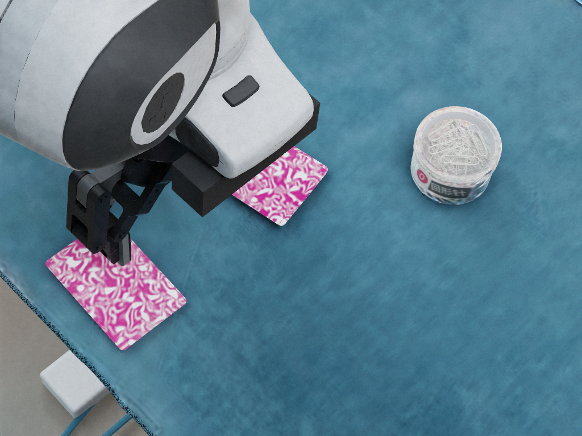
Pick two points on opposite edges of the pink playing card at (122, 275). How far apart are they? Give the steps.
Real size ≈ 5.7 cm
Opposite edges: (84, 309), (146, 255)
Size in pixels = √((146 - 84)² + (309 - 255)²) = 82 px
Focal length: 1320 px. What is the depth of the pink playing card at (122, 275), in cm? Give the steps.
Distance = focal length × real size / size in pixels = 1320 × 5.7 / 82 = 91.8 cm
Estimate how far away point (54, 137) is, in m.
0.59
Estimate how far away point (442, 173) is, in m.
0.91
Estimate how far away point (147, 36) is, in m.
0.58
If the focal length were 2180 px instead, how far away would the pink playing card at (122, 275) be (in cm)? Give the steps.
Distance = focal length × real size / size in pixels = 2180 × 5.7 / 82 = 151.5 cm
